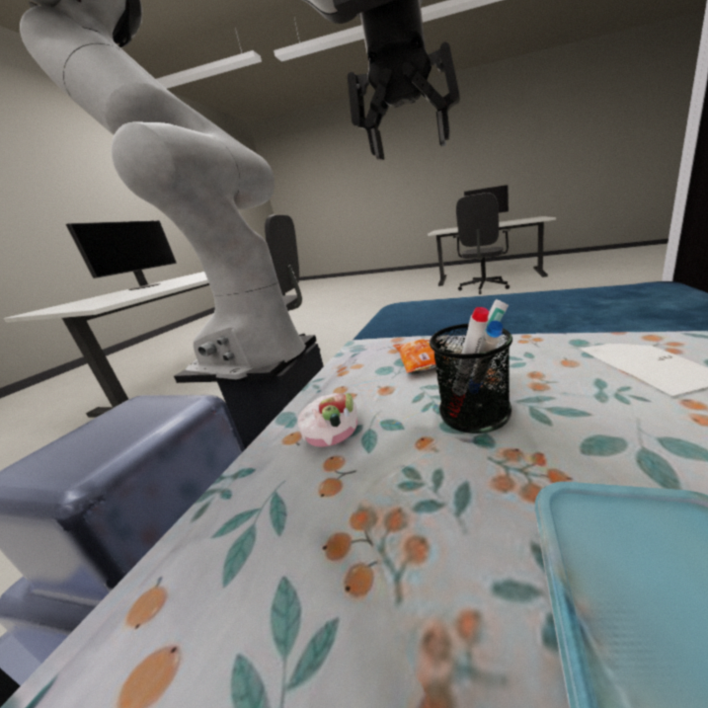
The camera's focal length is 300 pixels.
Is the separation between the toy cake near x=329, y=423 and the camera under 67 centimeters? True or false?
true
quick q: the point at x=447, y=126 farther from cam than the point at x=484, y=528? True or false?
true
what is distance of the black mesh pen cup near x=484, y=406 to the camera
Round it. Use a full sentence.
From where the picture was taken, the black mesh pen cup near x=484, y=406 is about 30 centimeters away.
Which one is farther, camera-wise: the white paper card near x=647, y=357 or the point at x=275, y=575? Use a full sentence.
Looking at the white paper card near x=647, y=357 and the point at x=275, y=575, the one further back is the white paper card near x=647, y=357.
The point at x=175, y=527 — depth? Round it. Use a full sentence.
In this image, the depth of the point at x=175, y=527 is roughly 32 centimeters.
